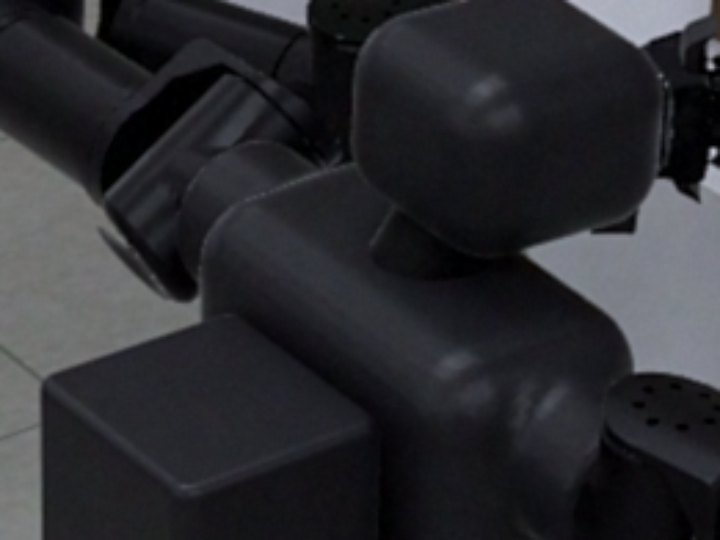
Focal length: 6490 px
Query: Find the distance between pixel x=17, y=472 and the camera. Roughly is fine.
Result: about 19 feet
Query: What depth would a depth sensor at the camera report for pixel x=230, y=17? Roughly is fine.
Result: about 14 feet
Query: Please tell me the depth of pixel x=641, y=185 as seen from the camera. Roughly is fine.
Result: about 12 feet
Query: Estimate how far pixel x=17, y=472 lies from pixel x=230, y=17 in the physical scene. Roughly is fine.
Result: about 5 feet
